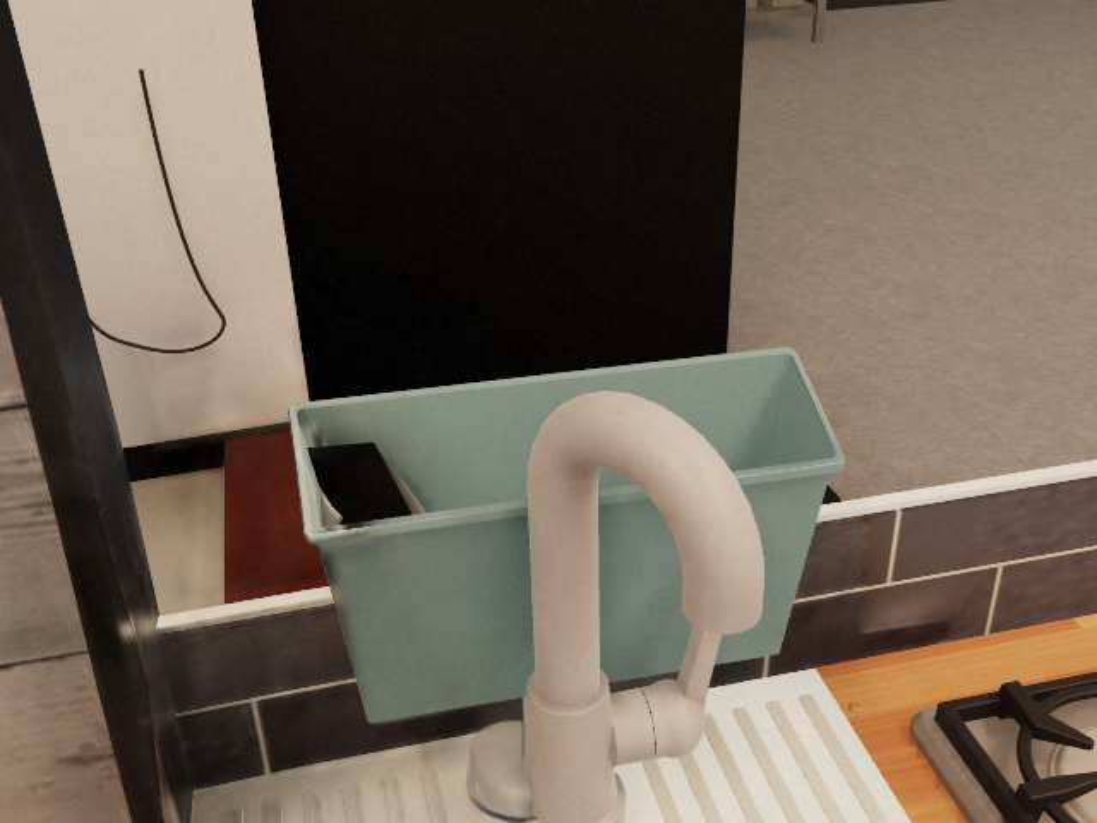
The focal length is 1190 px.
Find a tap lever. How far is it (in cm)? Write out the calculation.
Position in the image: (686, 712)
Edges: (644, 687), (705, 698)
Apparent span = sqrt((705 - 644)**2 + (698 - 687)**2) = 62 px
Physical span ~ 2.7 cm
Depth = focal length * physical span / apparent span = 1190 * 2.7 / 62 = 51.8 cm
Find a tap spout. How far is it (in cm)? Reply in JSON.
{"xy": [563, 463], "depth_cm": 41.7}
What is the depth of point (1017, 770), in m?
0.544
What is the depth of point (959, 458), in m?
1.747
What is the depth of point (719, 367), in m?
0.520
